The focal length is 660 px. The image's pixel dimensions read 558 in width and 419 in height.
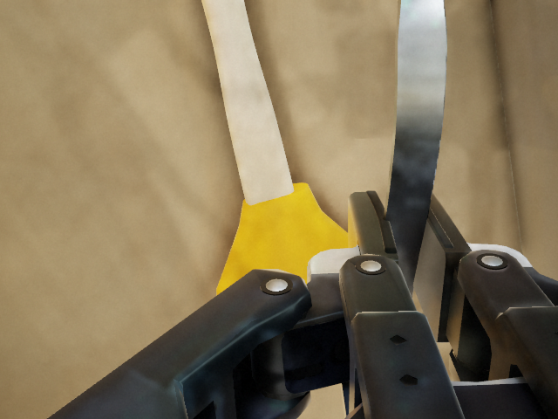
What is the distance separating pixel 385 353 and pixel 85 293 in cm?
20.6

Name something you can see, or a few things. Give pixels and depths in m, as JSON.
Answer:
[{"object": "silver pasta server", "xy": [418, 68], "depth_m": 0.133}]

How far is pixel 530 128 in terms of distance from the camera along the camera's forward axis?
25.6 centimetres

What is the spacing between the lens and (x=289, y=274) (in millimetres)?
123

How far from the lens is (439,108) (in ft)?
0.44

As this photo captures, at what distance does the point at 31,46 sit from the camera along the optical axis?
0.22 meters

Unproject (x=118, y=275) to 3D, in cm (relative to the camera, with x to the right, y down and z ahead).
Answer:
(-6.7, 2.7, 27.4)

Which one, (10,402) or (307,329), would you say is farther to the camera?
(10,402)

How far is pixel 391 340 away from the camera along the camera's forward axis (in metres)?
0.10

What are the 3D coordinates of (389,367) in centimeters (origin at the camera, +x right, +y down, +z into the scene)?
(1.5, 2.2, 9.1)

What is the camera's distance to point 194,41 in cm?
23.1

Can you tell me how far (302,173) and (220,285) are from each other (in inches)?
2.25

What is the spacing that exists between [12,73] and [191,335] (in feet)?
0.51

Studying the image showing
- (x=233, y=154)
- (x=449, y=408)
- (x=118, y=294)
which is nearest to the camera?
(x=449, y=408)

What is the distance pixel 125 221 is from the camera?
26.1 cm

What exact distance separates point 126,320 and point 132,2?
13.7cm

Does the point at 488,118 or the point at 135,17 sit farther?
the point at 488,118

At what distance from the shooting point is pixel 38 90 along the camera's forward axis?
0.23 meters
